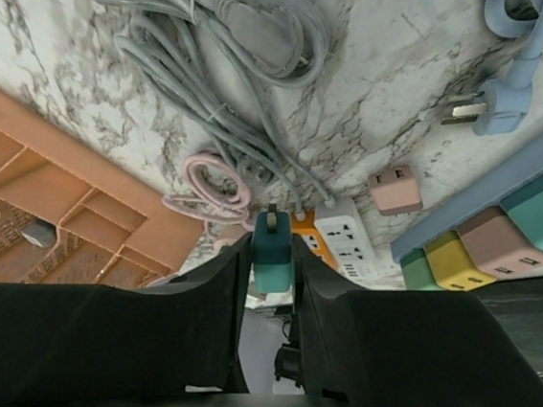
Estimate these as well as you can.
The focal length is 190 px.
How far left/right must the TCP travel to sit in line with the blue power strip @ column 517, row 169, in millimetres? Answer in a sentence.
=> Relative to the jaws, the side-to-side position of the blue power strip @ column 517, row 169 is 199 mm to the right.
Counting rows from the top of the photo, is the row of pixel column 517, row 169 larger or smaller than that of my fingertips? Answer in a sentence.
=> The row number is smaller for pixel column 517, row 169.
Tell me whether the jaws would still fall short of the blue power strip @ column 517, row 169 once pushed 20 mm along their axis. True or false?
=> True
